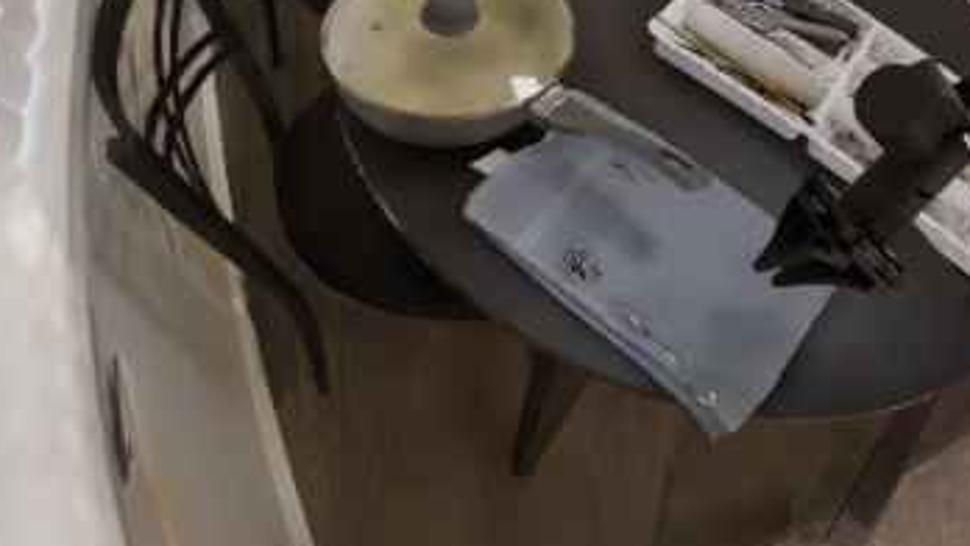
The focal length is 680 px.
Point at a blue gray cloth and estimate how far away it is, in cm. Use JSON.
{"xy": [712, 299], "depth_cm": 63.7}
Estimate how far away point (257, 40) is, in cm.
167.0
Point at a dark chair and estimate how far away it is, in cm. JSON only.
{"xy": [374, 277], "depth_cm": 93.8}
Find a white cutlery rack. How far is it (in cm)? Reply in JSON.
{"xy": [753, 51], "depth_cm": 77.8}
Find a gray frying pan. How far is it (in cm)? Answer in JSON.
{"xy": [447, 135], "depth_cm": 64.4}
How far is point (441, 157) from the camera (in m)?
0.684
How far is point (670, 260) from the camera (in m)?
0.650
